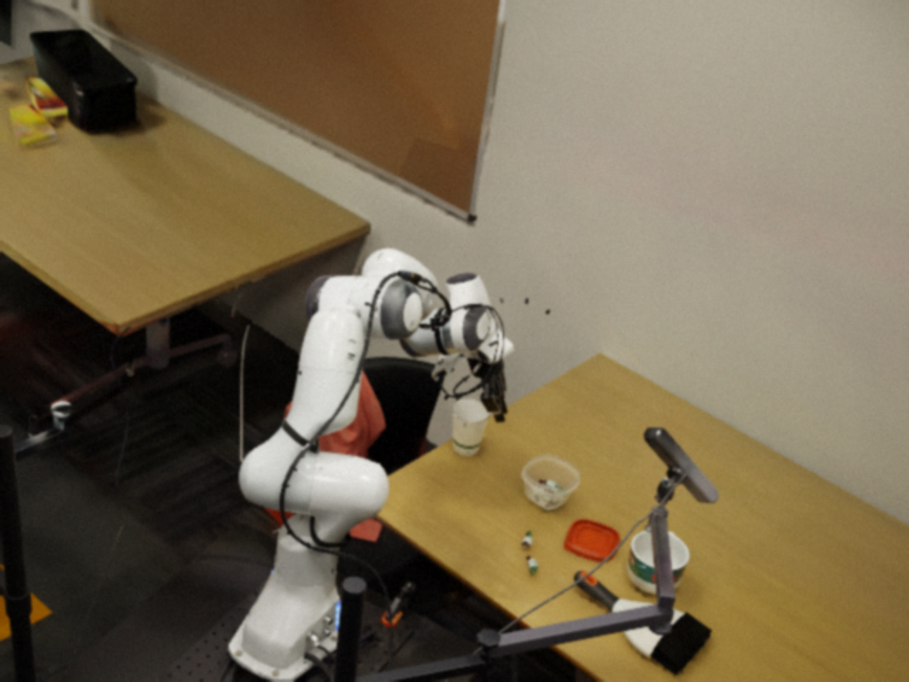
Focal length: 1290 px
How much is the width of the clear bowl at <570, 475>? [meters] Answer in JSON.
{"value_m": 0.12}
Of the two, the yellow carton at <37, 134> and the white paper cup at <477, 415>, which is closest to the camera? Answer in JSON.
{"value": "white paper cup"}
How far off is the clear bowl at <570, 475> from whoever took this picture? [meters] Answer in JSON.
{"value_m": 2.88}
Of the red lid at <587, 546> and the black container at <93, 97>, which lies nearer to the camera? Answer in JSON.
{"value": "red lid"}
